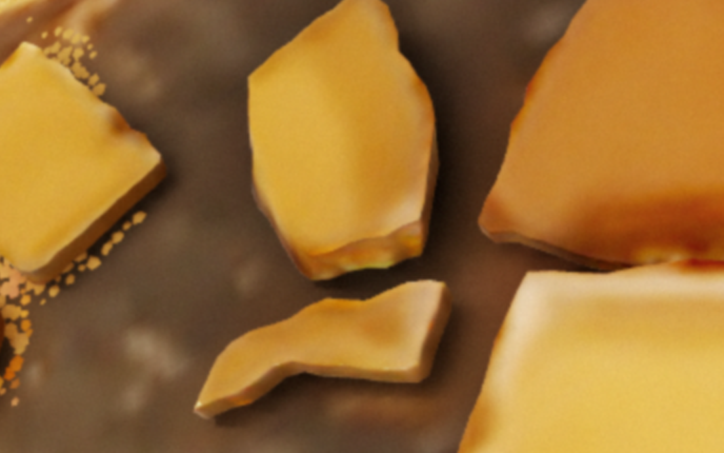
camera depth of the spot at pixel (351, 233) = 11.1 cm
the spot at pixel (326, 360) z-depth = 10.6 cm
true distance the spot at pixel (160, 111) to the spot at pixel (705, 145) = 7.7 cm
the spot at pixel (703, 387) camera range = 7.7 cm
depth gap the spot at pixel (160, 111) vs the spot at pixel (460, 413) = 4.2 cm
the spot at pixel (705, 145) depth value = 10.2 cm
camera range to the spot at pixel (94, 25) = 15.9 cm
